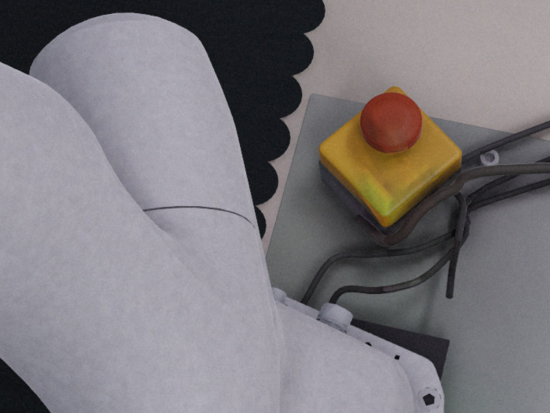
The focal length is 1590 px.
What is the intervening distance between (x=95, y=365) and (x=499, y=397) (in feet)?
1.58

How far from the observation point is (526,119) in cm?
119.8

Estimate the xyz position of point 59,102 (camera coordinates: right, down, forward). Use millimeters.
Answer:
(-92, -45, 681)

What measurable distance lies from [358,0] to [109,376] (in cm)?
60.4

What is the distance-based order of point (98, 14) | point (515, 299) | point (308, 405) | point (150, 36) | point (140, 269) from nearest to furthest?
point (140, 269) < point (150, 36) < point (308, 405) < point (515, 299) < point (98, 14)

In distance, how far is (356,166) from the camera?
3.697 feet

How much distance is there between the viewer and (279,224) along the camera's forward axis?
1.18 metres

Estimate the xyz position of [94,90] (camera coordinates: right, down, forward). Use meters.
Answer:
(-0.088, -0.057, 0.776)

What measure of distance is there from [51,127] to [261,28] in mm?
599

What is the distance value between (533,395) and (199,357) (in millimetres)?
458

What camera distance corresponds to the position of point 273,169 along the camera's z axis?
1.20 meters

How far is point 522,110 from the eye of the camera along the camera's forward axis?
3.941ft

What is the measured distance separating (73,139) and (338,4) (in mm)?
606

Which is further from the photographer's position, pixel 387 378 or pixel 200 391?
pixel 387 378

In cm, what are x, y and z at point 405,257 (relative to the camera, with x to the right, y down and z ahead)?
(9.6, 3.8, 116.4)

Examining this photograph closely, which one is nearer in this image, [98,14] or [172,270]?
[172,270]

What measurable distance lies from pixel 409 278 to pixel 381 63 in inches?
6.97

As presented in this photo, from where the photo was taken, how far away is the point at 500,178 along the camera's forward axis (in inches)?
45.99

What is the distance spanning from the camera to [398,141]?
1.10 meters

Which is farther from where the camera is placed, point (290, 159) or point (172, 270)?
point (290, 159)

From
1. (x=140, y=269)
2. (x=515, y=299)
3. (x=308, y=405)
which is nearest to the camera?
(x=140, y=269)

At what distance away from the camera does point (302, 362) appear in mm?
1003

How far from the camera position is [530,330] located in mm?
1136
